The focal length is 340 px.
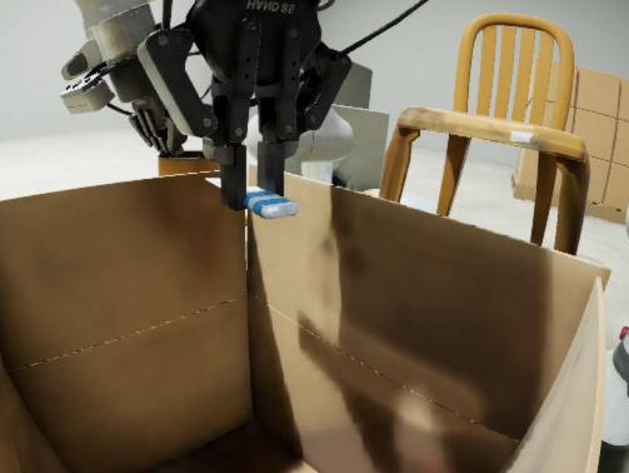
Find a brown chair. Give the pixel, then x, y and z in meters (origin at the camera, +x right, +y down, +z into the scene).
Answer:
(408,127), at (0.166, -0.194, 0.560)

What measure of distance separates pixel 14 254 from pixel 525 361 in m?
0.343

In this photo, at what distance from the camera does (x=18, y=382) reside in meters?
0.184

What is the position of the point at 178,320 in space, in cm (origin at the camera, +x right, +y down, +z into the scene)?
(-12.8, 8.0, 29.4)

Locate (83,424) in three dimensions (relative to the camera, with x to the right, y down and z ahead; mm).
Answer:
(-223, 183, 236)

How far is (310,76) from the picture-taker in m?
0.203

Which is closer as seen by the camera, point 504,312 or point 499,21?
point 504,312

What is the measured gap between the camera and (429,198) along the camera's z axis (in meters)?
1.878

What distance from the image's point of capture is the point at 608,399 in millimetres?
335

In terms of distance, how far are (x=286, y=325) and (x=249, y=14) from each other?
25.8 cm

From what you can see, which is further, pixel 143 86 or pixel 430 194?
pixel 430 194

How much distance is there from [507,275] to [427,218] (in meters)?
0.058

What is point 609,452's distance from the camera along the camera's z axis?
1.006 ft

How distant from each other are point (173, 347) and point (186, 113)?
0.237 meters

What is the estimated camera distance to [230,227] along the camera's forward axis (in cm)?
31.2

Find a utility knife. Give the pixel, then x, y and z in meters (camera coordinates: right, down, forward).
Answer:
(263,208), at (-0.027, -0.015, 0.174)

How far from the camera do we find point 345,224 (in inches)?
9.30

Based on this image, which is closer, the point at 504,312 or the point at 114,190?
the point at 504,312

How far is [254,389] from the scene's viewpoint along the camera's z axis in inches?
15.46
